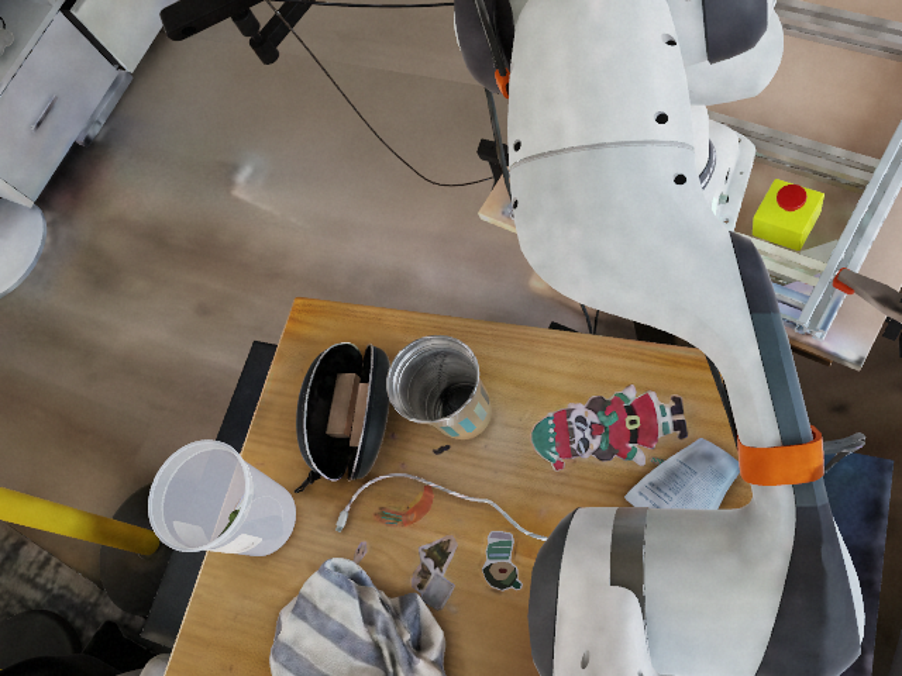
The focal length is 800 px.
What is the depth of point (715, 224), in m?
0.444
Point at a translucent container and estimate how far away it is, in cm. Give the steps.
Location: (203, 510)
Edges: (149, 492), (294, 501)
Size in pixels = sqrt((294 - 149)^2 + (501 - 492)^2) = 145 px
Physical size: about 16.1 cm
Depth = focal length * physical size / size in pixels = 800 * 16.1 / 145 = 88.8 cm
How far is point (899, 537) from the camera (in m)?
1.570
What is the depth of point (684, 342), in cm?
134.7
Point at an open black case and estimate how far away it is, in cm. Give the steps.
Location: (333, 362)
Edges: (341, 477), (344, 342)
Size in pixels = sqrt((344 - 341)^2 + (477 - 342)^2) = 135 px
Physical size: about 16.0 cm
Depth = focal length * physical size / size in pixels = 800 * 16.0 / 135 = 94.8 cm
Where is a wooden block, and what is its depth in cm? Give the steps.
Location: (336, 418)
Edges: (337, 437), (349, 373)
Size in pixels = sqrt((349 - 337)^2 + (437 - 373)^2) = 65 px
Physical size: about 7.8 cm
Depth = focal length * physical size / size in pixels = 800 * 7.8 / 65 = 96.0 cm
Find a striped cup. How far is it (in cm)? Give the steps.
Location: (441, 379)
Edges: (393, 362), (490, 404)
Size in pixels = sqrt((490 - 393)^2 + (404 - 362)^2) = 106 px
Physical size: about 11.9 cm
Depth = focal length * physical size / size in pixels = 800 * 11.9 / 106 = 89.8 cm
